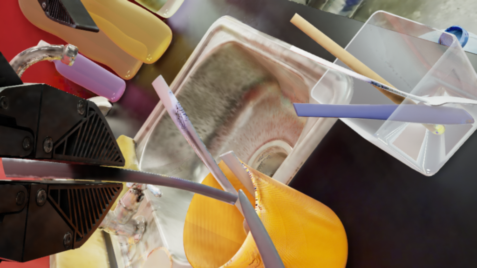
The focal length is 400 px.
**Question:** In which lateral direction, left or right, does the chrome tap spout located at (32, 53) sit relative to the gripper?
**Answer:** left

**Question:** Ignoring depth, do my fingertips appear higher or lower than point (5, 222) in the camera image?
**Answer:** higher

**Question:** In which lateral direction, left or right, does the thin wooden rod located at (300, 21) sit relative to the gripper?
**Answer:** right

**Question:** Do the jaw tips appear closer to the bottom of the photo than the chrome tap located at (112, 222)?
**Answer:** nope

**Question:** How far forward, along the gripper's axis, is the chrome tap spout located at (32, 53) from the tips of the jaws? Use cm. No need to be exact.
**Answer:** 20

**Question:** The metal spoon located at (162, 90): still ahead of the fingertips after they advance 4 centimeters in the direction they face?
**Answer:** yep

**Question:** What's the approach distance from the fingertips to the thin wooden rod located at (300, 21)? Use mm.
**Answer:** 81

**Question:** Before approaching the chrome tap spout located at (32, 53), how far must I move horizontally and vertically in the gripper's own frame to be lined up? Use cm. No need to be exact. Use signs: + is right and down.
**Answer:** -17, -13

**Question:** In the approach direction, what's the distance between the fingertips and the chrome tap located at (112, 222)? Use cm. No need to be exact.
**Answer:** 33

